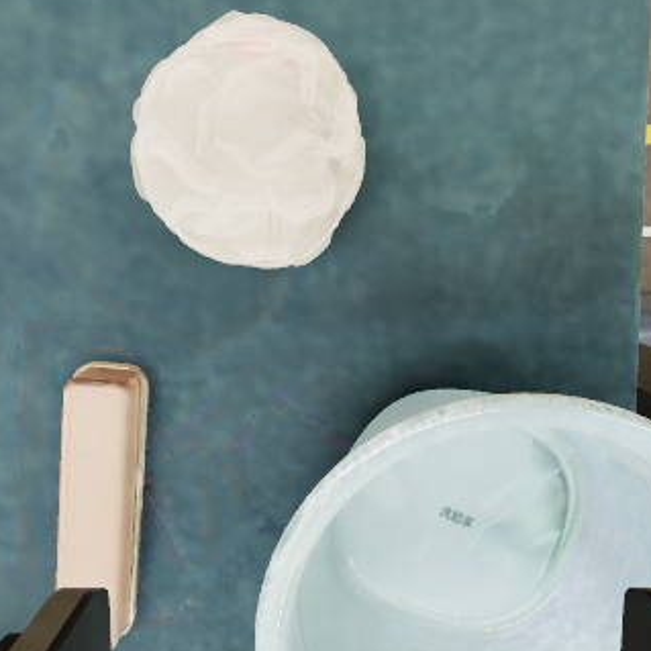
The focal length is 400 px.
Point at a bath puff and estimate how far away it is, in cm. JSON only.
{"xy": [227, 96], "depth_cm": 17.3}
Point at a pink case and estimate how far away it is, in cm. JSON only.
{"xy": [88, 509], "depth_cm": 26.1}
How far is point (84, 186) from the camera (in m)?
0.27
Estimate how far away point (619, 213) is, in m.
0.27
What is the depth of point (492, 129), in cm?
26.4
